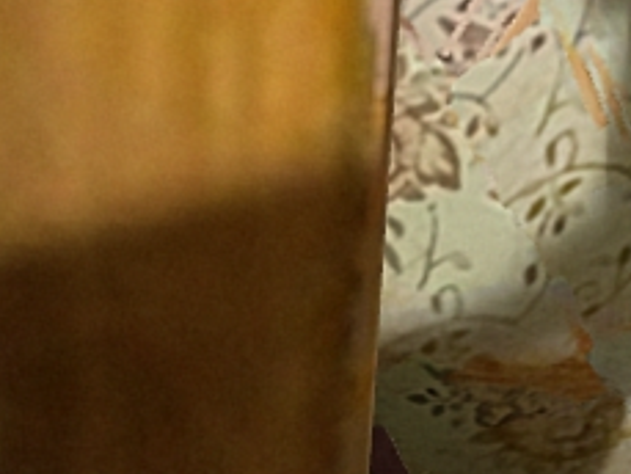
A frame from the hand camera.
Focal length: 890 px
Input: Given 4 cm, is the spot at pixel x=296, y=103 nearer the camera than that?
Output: no
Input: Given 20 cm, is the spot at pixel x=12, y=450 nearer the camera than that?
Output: yes
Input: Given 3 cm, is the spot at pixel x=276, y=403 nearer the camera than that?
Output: no
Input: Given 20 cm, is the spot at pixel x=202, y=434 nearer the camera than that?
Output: yes
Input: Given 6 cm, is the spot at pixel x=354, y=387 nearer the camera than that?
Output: no
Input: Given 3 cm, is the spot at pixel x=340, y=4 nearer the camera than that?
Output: no
